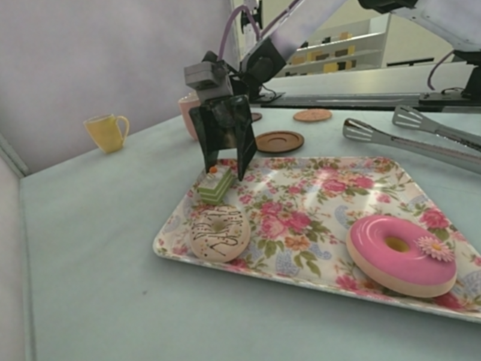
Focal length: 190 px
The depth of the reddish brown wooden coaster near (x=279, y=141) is 43.0 cm.
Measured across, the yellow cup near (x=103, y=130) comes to 10.9 cm.
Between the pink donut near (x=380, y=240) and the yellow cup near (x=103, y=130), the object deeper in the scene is the yellow cup.
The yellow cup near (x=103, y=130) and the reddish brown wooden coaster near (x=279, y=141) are 48.7 cm apart.
